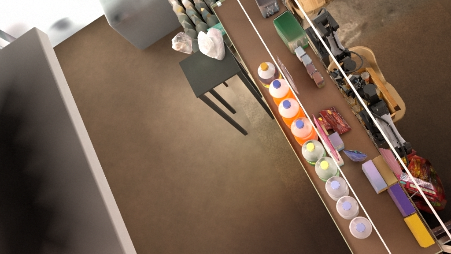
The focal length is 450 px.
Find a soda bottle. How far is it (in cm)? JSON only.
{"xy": [311, 155], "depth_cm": 179.9}
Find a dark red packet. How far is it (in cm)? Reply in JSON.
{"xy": [341, 124], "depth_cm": 204.1}
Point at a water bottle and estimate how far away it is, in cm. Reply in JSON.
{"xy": [346, 204], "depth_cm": 164.7}
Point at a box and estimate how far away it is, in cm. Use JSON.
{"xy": [374, 181], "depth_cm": 182.1}
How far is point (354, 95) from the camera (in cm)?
237.0
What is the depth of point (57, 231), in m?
1.08
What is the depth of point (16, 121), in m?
1.18
